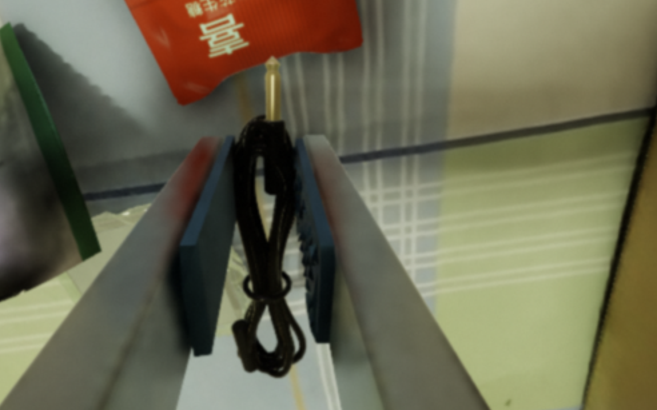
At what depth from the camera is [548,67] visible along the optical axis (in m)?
0.131

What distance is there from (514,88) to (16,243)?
0.164 metres

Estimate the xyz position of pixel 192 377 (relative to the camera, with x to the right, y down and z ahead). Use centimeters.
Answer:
(-7.3, 9.1, 17.6)

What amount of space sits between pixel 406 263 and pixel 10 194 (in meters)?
0.147

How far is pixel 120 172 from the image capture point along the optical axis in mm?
124

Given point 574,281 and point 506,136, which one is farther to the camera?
point 574,281

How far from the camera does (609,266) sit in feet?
0.585

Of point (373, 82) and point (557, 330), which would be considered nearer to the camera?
point (373, 82)

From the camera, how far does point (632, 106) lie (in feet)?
0.467

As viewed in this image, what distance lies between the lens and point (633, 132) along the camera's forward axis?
0.485 feet

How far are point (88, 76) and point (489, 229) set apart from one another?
170 millimetres

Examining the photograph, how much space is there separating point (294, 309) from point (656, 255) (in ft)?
0.495

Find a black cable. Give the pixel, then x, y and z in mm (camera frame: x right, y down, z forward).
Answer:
[271, 131], at (-14, -17, 78)

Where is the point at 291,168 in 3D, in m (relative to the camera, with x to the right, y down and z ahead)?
(-0.010, -0.009, 0.085)

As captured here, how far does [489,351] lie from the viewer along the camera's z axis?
0.195m

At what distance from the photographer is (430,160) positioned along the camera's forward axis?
141 millimetres

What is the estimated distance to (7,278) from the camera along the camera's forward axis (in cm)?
7.5

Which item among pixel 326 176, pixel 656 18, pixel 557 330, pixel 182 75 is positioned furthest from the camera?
pixel 557 330
